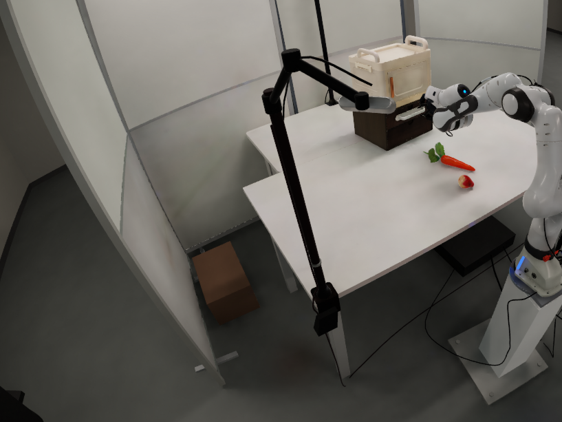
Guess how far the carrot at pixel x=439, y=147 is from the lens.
Roughly 5.3 feet from the viewpoint.
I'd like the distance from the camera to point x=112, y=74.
Roughly 5.7 feet.
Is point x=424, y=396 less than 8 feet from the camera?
yep
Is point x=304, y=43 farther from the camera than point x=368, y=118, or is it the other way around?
I think point x=304, y=43.
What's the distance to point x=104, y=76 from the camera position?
Maybe 5.6 feet.
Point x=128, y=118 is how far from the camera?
It's about 6.2 feet away.
